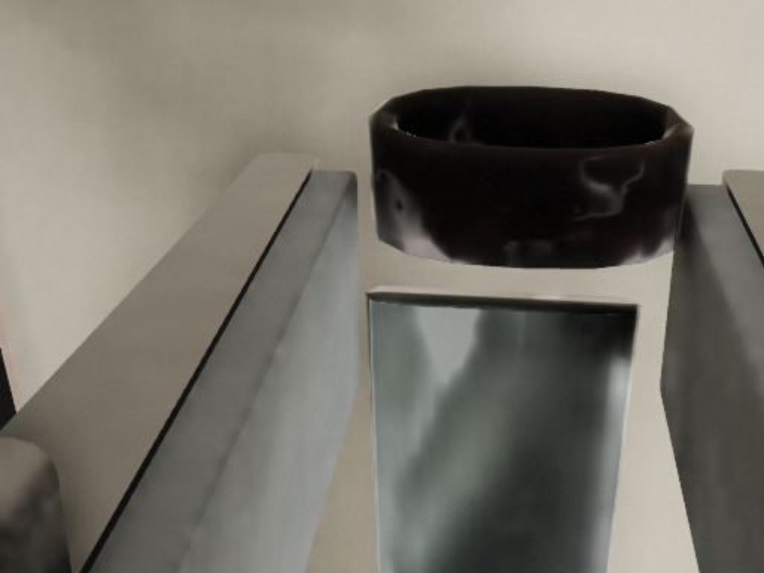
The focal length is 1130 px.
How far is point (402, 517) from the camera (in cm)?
9.9
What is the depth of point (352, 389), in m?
0.085
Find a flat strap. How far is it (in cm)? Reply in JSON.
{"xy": [507, 560], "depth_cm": 10.1}
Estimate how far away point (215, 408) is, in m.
0.051
